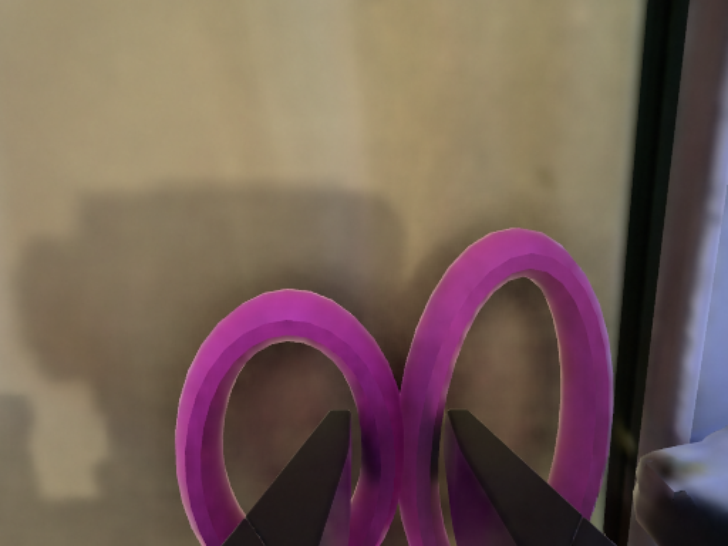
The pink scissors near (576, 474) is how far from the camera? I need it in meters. 0.104 m
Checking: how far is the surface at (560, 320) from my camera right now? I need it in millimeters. 97 mm
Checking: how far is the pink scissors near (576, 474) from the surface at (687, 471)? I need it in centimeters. 2.3 cm
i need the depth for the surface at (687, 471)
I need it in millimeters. 106 mm
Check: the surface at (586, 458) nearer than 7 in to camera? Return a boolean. true
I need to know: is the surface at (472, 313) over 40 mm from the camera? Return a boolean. true
